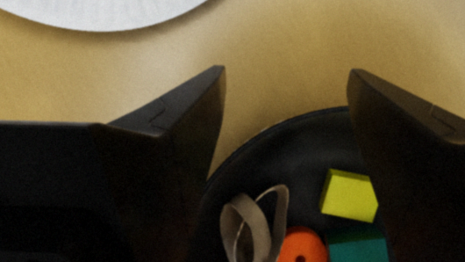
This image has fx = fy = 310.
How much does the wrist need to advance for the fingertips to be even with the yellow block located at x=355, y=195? 3.0 centimetres.
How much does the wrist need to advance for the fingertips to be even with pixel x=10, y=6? 6.8 centimetres.
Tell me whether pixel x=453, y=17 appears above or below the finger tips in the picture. Above.
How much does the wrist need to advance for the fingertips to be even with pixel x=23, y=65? 7.1 centimetres.
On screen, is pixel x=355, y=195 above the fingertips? Nope.
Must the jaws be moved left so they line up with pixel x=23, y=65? Yep.
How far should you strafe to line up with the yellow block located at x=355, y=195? 4.8 centimetres to the right.
